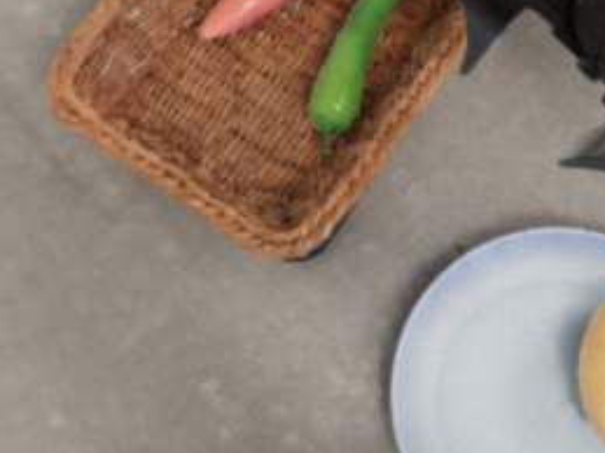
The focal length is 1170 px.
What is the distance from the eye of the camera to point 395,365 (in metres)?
0.672

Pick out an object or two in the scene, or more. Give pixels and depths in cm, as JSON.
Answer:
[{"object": "green chili pepper", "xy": [353, 52], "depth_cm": 70.2}]

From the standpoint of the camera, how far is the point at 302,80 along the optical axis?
0.734 metres

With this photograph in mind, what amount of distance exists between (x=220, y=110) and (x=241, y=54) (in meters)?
0.050

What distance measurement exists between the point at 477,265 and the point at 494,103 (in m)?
0.113

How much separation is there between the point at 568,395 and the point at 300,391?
0.157 metres

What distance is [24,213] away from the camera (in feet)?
2.444

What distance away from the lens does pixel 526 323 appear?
69.6 centimetres

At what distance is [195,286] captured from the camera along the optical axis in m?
0.723

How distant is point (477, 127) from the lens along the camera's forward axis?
738mm

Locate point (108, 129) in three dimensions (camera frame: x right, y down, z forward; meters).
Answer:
(-0.110, -0.056, 0.675)

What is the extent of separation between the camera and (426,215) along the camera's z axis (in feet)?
2.376

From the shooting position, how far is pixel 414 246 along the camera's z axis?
719 millimetres

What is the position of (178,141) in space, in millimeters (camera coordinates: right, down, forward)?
(-76, -53, 725)
